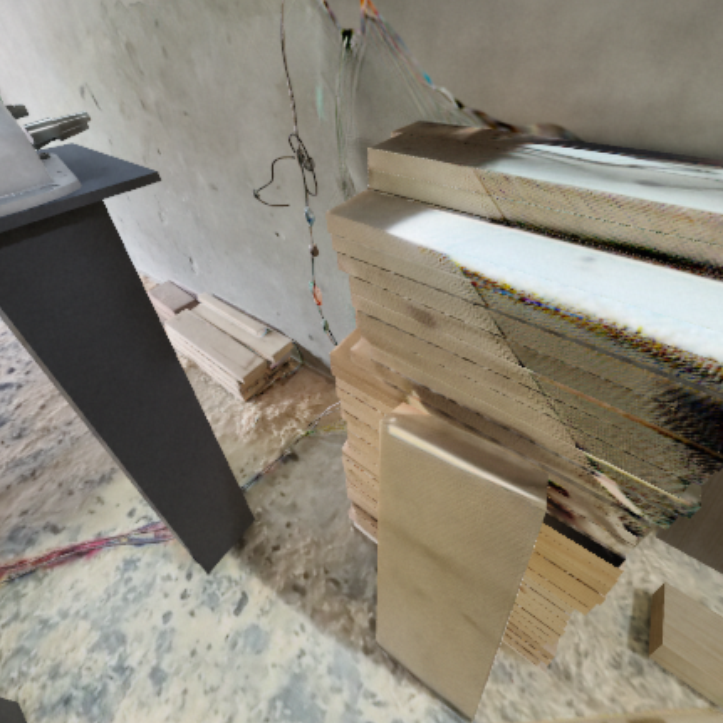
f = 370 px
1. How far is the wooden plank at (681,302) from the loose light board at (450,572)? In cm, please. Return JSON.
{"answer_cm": 50.4}
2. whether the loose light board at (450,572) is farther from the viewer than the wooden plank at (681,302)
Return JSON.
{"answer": true}
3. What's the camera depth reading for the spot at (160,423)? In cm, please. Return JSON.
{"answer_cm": 70.4}
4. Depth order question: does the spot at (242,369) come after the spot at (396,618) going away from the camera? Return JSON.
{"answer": true}
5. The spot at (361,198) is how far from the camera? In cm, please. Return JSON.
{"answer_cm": 47.0}
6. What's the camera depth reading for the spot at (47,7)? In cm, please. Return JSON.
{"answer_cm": 99.2}
